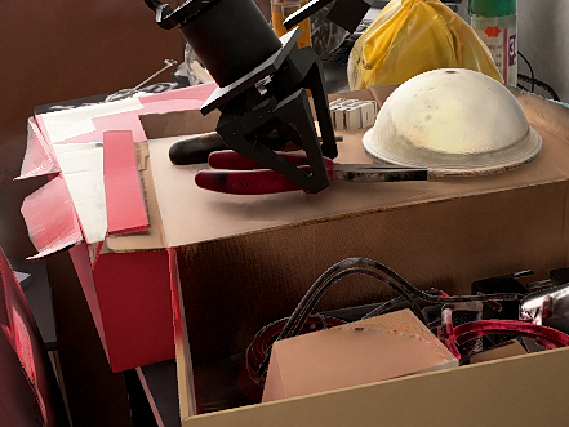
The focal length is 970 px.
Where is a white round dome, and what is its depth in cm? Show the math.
Pixel: (483, 129)
Edge pixels: (375, 122), (527, 122)
Size in pixels = 527 - 375 = 152 px
True size ≈ 11.8 cm
Depth = focal length · true size / size in pixels = 970 · 11.8 / 152 = 75.3 cm
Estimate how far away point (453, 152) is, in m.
0.737
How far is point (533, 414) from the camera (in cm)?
53.1
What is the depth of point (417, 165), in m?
0.742
